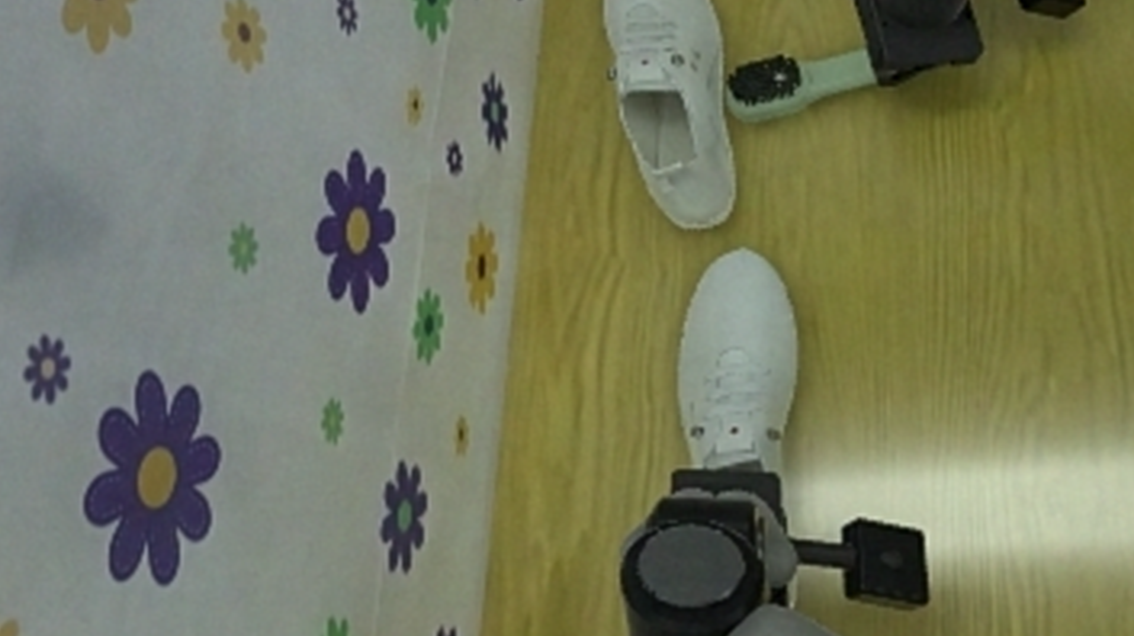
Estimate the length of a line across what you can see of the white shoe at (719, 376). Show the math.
Actual size: about 8.4 cm
Edges: (678, 374), (795, 382)
Size in pixels = sqrt((795 - 678)^2 + (382 - 374)^2) = 117 px
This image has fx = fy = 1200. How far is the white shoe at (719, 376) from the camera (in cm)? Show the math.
Depth = focal length * actual size / size in pixels = 1200 * 8.4 / 117 = 86.2 cm
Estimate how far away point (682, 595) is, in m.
0.519
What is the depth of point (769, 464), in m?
0.780
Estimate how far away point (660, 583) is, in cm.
52.7
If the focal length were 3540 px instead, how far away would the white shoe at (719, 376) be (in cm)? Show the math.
Depth = focal length * actual size / size in pixels = 3540 * 8.4 / 117 = 254.2 cm
